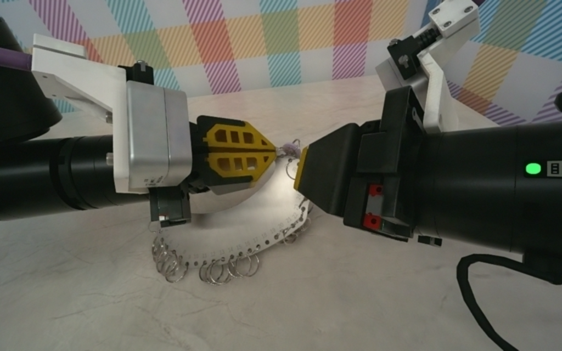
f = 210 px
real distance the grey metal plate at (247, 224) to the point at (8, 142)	167 millimeters
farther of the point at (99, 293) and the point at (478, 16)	the point at (99, 293)
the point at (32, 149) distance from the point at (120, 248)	140 millimeters
